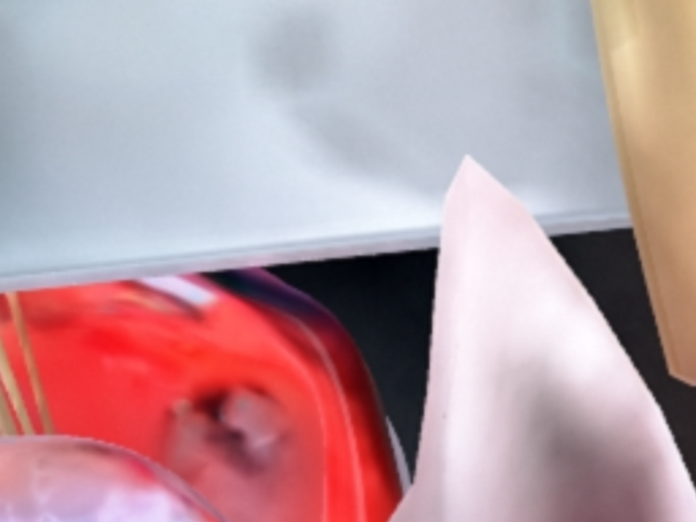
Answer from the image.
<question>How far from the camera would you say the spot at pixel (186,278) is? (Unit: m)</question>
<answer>Approx. 0.404 m</answer>
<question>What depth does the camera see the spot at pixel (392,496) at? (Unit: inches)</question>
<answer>Approx. 15.8 in</answer>
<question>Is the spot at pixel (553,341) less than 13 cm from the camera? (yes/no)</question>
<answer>Yes</answer>
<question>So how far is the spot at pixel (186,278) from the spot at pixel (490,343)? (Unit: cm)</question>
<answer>Approx. 33.6 cm</answer>
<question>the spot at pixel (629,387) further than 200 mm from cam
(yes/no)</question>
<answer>No</answer>
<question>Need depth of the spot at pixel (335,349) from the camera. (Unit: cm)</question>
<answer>Approx. 39.4 cm</answer>
